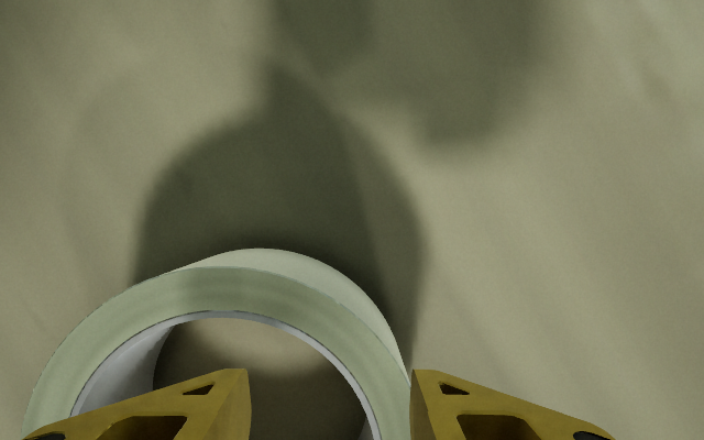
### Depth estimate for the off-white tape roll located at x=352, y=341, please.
~4.4 inches

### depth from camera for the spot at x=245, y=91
~6.2 inches

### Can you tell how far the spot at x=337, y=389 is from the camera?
~6.4 inches

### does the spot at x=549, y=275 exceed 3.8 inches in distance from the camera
yes

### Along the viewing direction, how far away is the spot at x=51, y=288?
~6.3 inches

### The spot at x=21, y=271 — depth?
~6.3 inches

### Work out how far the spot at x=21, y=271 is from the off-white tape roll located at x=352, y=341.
~5.0 inches

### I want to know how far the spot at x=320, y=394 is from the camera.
~6.4 inches

